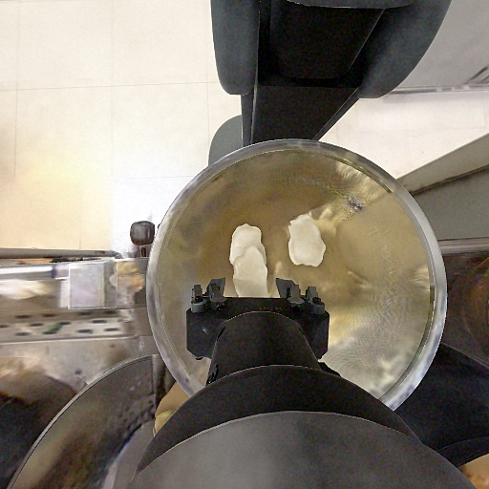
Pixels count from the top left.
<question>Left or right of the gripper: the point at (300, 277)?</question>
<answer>right</answer>
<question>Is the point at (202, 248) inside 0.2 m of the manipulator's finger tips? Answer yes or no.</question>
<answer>yes</answer>
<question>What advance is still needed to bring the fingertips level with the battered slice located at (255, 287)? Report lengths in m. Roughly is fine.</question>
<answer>0.01 m</answer>
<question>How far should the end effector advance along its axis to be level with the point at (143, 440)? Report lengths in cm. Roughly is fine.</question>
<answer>4 cm</answer>
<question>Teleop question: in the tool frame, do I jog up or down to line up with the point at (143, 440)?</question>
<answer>down</answer>
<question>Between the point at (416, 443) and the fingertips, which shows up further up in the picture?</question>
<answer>the fingertips</answer>
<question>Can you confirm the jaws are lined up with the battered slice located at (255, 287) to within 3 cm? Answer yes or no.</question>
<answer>yes</answer>
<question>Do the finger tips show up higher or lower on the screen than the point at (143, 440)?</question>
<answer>higher</answer>
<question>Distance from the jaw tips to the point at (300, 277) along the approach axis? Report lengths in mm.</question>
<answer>25 mm</answer>
